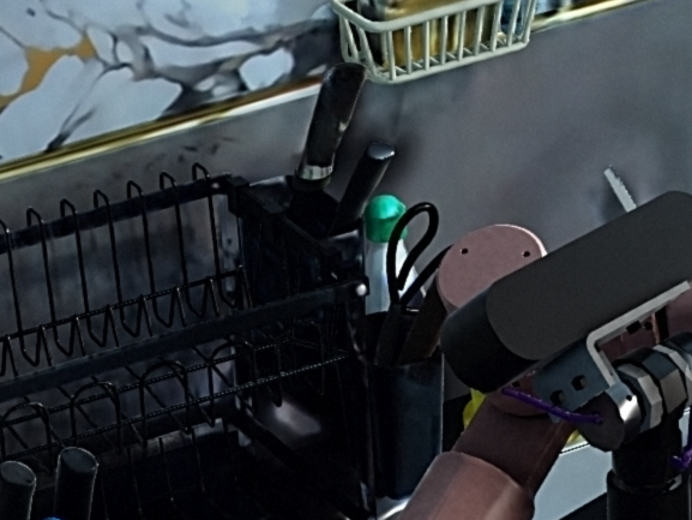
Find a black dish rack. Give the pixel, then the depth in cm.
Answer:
[246,438], 304.1 cm

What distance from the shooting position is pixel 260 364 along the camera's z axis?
301.8cm

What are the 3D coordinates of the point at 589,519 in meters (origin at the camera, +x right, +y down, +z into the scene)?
(0.123, 0.130, 2.000)

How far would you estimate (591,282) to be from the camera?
186.0 centimetres

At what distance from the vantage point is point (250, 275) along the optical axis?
9.672ft

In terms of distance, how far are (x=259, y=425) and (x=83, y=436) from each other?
0.31 m

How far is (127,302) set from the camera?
2.94 metres

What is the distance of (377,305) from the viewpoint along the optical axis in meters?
3.08

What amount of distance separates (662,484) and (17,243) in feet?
3.56

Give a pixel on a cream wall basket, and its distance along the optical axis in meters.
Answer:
(374, 75), 3.013 meters

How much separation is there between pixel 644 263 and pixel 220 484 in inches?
47.70

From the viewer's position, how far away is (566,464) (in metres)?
3.14

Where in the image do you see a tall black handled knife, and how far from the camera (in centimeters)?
(338,115), 284.3 centimeters

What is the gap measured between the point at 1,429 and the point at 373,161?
13.10 inches

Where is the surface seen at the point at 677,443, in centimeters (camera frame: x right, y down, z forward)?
(15.7, 8.7, 187.9)

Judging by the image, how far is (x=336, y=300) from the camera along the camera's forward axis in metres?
2.78

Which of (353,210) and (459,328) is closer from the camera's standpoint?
(459,328)

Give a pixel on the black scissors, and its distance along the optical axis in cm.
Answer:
(389, 336), 288.7 cm

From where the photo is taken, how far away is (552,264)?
1852 mm

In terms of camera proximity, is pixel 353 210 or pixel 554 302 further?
pixel 353 210
